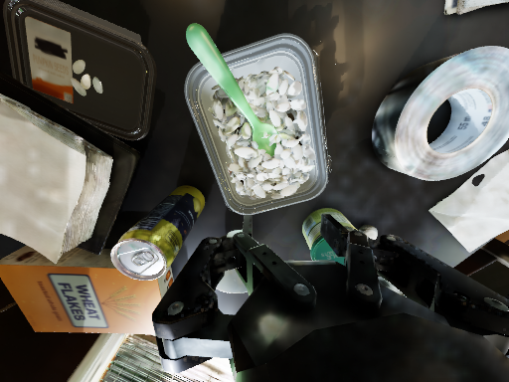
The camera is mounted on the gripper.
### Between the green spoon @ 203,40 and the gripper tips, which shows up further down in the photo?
the gripper tips

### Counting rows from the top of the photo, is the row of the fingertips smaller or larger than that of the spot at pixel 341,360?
smaller

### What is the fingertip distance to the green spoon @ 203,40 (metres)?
0.19 metres

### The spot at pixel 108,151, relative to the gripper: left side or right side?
left

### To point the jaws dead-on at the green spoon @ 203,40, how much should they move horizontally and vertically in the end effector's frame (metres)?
left 0.08 metres, then up 0.17 metres

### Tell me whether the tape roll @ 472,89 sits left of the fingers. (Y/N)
N

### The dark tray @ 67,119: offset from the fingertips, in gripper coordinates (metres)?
left 0.27 metres, then up 0.11 metres, then forward 0.07 metres

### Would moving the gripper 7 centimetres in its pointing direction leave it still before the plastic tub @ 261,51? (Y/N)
N

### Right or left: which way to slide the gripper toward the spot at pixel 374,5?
right

